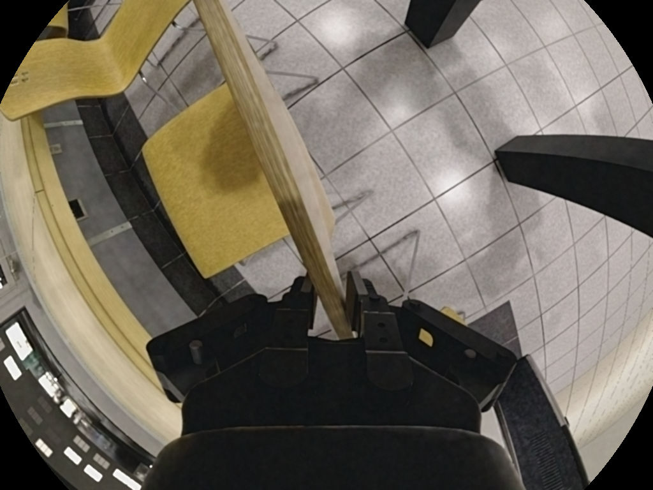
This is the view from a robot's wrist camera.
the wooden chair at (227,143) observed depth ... 18.5 in
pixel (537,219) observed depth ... 31.1 in
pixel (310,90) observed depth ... 30.9 in
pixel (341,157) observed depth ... 33.9 in
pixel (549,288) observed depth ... 34.6 in
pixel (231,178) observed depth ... 19.4 in
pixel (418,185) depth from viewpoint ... 33.5 in
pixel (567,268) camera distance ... 32.4 in
